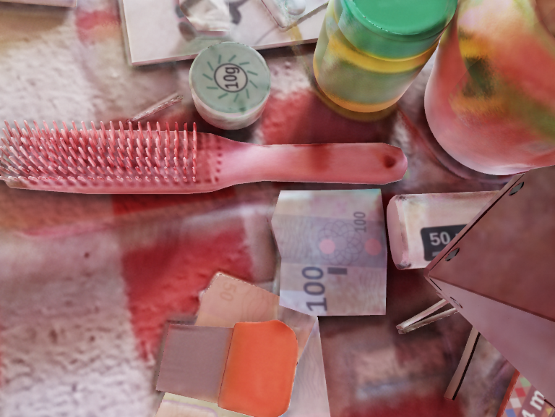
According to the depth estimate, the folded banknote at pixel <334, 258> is 12 in from the camera.
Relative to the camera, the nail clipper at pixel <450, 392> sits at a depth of 11 in.
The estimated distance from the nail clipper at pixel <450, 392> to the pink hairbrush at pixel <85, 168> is 10 in.
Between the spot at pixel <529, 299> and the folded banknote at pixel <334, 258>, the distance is 8 in.
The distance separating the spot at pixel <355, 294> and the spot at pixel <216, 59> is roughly 6 in.
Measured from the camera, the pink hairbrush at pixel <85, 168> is 12 in away.
